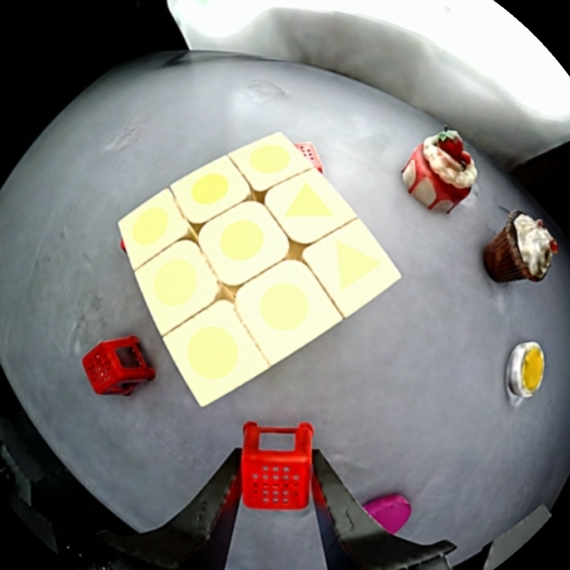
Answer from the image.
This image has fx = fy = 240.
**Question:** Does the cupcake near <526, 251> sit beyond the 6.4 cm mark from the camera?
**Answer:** yes

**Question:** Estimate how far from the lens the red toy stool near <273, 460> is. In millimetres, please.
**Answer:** 80 mm

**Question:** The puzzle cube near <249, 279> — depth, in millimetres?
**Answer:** 84 mm

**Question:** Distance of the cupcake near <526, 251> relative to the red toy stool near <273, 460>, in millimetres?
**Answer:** 225 mm

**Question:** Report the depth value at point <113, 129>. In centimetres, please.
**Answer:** 23 cm

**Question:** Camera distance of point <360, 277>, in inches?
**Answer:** 3 in

